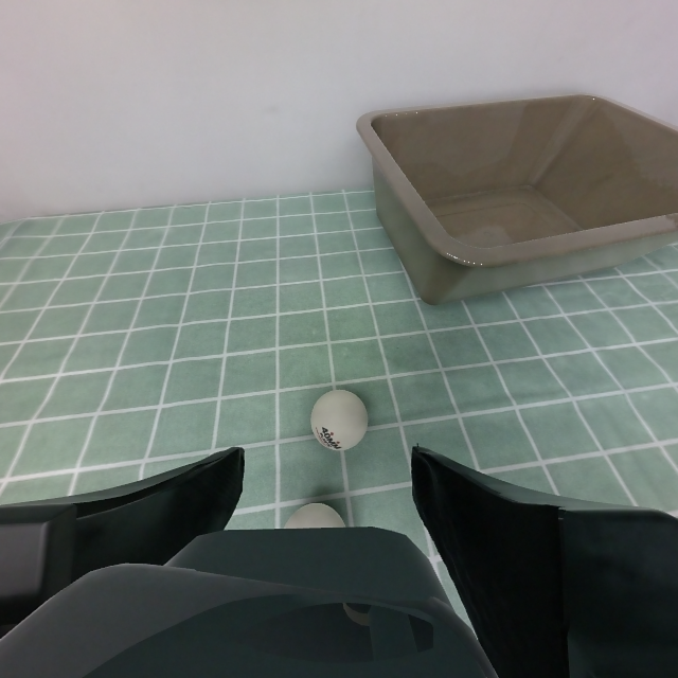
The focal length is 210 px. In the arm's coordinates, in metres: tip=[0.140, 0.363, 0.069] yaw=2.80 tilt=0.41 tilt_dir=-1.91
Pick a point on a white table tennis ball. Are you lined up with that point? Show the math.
White table tennis ball: at (335, 413)
Going straight down, the gripper lands at: (334, 460)
Offset right in the picture ≈ 0.001 m
Offset up in the picture ≈ 0.027 m
Picture right, in the arm's axes = (cos(yaw), sin(yaw)) = (cos(2.80), sin(2.80)) = (-0.942, 0.335)
Picture up, in the arm's axes = (-sin(yaw), cos(yaw)) = (-0.335, -0.942)
Move = offset right × picture right + offset up × picture up = 0.001 × (-0.942, 0.335) + 0.027 × (-0.335, -0.942) = (-0.010, -0.025) m
Goal = tip + move = (0.140, 0.363) + (-0.010, -0.025) = (0.130, 0.338) m
Length of the move = √((-0.010)² + (-0.025)²) = 0.027 m
Lined up (within 0.02 m)? 0.027 ≥ 0.02, so no
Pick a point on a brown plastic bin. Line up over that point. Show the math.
Brown plastic bin: at (507, 172)
Going straight down, the gripper lands at: (334, 460)
Offset right in the picture ≈ 0.237 m
Offset up in the picture ≈ 0.349 m
Picture right, in the arm's axes = (cos(yaw), sin(yaw)) = (cos(2.80), sin(2.80)) = (-0.942, 0.335)
Picture up, in the arm's axes = (-sin(yaw), cos(yaw)) = (-0.335, -0.942)
Move = offset right × picture right + offset up × picture up = 0.237 × (-0.942, 0.335) + 0.349 × (-0.335, -0.942) = (-0.340, -0.249) m
Goal = tip + move = (0.140, 0.363) + (-0.340, -0.249) = (-0.200, 0.114) m
Length of the move = √((-0.340)² + (-0.249)²) = 0.421 m
Lined up to begin with (within 0.02 m)? 0.421 ≥ 0.02, so no
